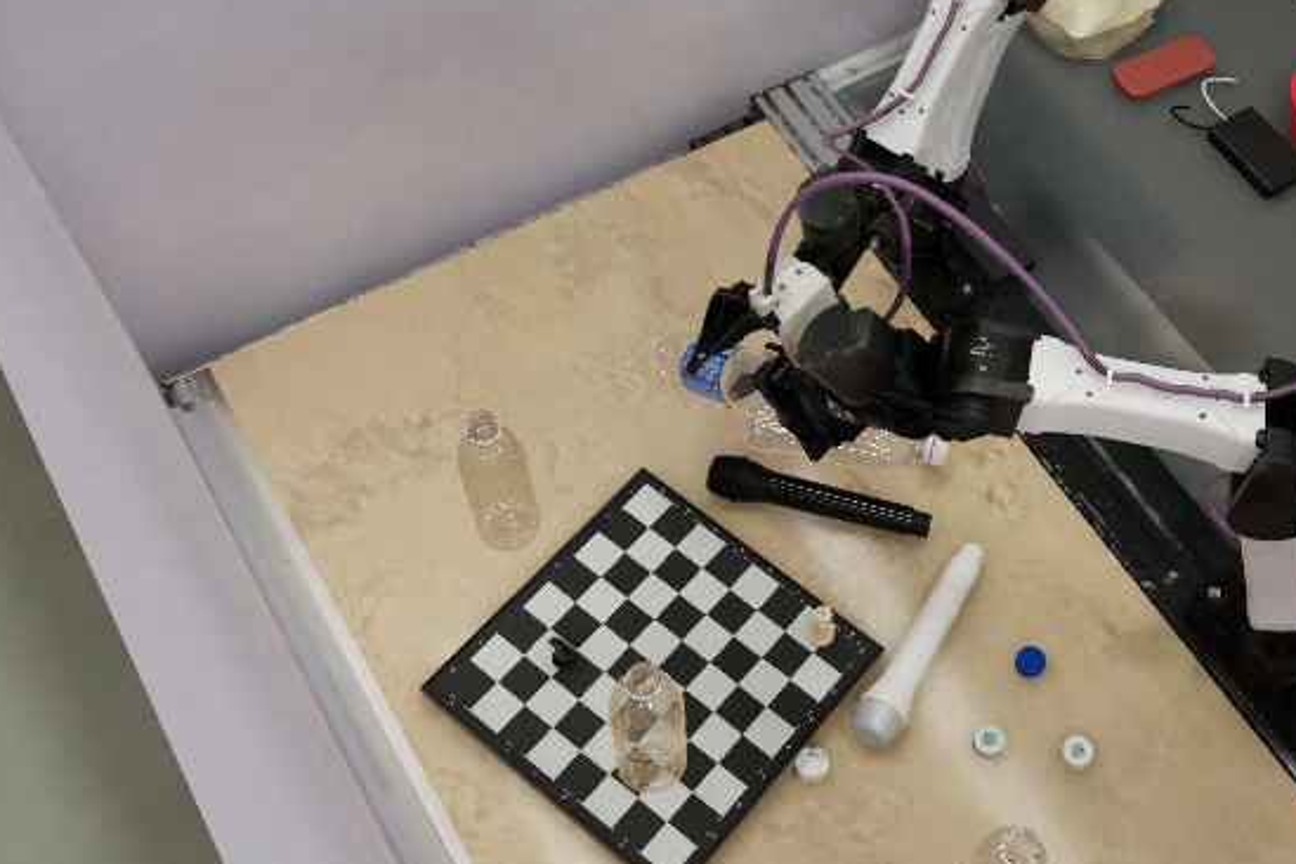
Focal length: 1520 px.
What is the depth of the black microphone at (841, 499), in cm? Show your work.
Physical size: about 23.3 cm
Edges: (708, 473), (932, 517)
Size in pixels = sqrt((932 - 708)^2 + (517 - 473)^2) = 228 px
Distance from the camera = focal length * physical size / size in pixels = 1520 * 23.3 / 228 = 155.3 cm
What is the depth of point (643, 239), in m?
1.740
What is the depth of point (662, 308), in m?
1.694
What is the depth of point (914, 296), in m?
1.725
